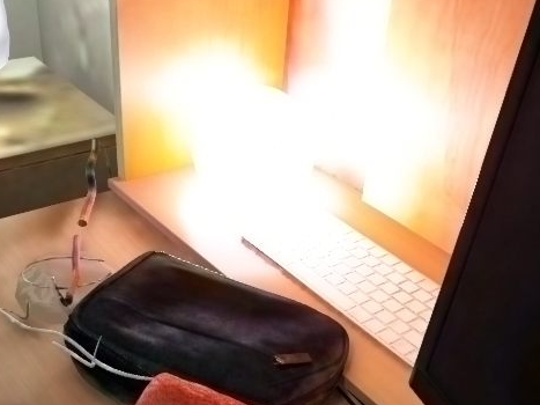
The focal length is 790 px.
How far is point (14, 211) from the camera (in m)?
1.210
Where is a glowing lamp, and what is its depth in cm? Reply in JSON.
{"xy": [230, 148], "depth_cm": 86.7}
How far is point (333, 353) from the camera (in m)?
0.697
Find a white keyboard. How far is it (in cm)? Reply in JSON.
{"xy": [346, 256], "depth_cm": 85.4}
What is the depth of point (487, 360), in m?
0.420
